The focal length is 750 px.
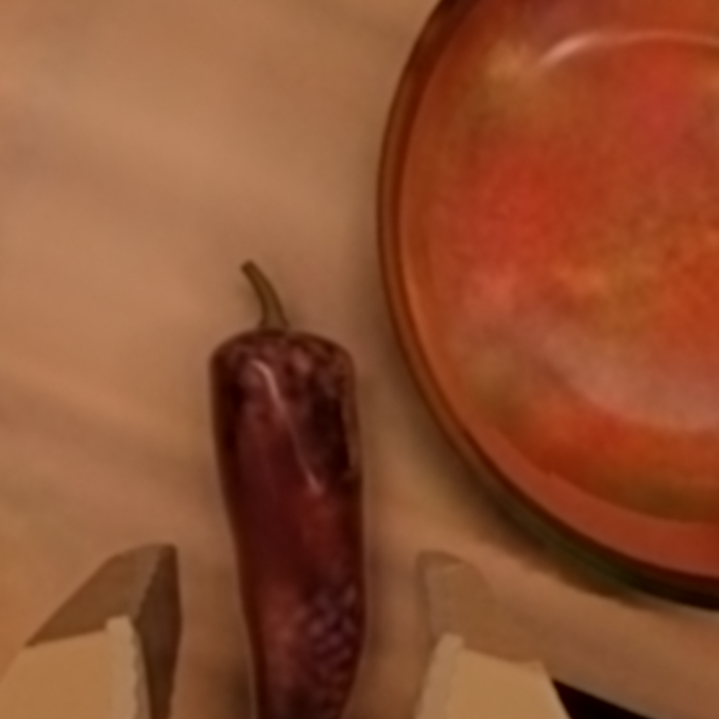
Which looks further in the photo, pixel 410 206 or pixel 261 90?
pixel 261 90

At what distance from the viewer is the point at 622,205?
0.241 m

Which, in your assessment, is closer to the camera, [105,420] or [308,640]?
[308,640]

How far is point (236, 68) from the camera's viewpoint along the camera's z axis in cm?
24.0

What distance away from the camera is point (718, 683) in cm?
24.6

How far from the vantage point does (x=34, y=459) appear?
0.743ft

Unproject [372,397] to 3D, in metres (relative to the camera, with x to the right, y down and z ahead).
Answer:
(0.004, 0.012, 0.239)

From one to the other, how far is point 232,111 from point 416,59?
0.234 feet

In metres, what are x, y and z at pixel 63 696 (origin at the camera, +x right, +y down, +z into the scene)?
(-0.041, 0.047, 0.102)

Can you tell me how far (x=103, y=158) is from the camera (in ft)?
0.767

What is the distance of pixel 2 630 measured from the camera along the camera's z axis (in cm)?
22.3

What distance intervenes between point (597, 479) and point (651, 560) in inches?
1.17

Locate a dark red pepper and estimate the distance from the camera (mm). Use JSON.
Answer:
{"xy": [315, 650], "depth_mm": 201}

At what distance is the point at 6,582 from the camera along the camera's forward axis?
0.223 meters

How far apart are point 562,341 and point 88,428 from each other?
15.0 cm

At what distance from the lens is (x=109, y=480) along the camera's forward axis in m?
0.229

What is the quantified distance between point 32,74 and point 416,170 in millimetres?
127
